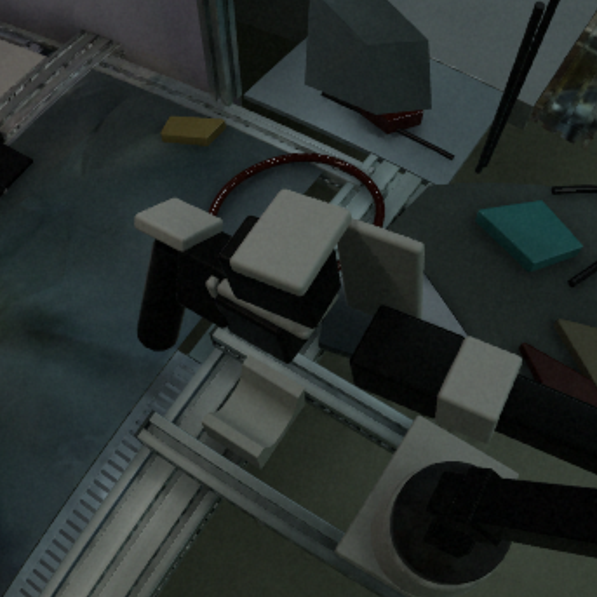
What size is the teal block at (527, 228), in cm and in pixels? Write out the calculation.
True size ~ 8.9 cm
Edges: (502, 205), (560, 260)
Size in pixels = sqrt((560 - 502)**2 + (260 - 205)**2) = 80 px
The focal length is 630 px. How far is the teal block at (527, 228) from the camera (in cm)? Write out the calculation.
Distance = focal length * true size / size in pixels = 630 * 8.9 / 80 = 70.1 cm
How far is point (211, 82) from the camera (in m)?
0.704
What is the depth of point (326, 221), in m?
0.219
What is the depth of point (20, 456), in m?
0.560
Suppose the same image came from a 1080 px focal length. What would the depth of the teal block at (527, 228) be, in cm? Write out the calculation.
Distance = focal length * true size / size in pixels = 1080 * 8.9 / 80 = 120.2 cm
